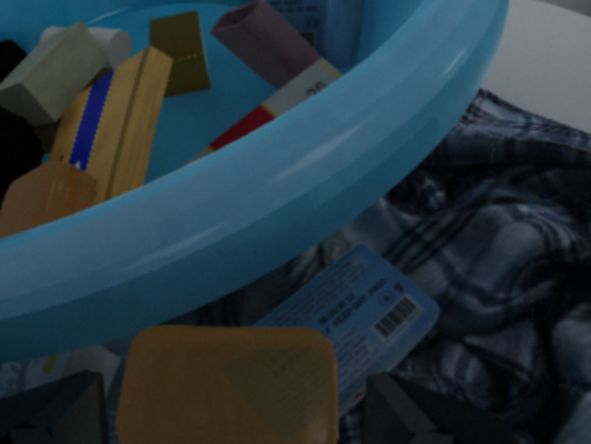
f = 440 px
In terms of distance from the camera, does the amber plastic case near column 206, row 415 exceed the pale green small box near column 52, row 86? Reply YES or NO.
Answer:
NO
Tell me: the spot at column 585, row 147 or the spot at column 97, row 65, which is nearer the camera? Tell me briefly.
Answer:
Going with the spot at column 585, row 147.
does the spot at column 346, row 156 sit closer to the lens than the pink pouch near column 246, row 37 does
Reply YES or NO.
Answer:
YES
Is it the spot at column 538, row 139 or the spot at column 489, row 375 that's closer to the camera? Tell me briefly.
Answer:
The spot at column 489, row 375 is in front.
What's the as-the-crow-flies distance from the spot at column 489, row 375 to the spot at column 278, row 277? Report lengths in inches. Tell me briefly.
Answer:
approx 3.7 in
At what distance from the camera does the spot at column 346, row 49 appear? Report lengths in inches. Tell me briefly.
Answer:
I'd say 7.2 in.
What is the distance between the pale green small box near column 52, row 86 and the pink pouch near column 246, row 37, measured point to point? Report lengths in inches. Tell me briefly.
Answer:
3.7 in or so.
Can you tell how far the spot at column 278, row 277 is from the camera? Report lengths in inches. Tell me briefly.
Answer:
Estimated at 7.2 in.
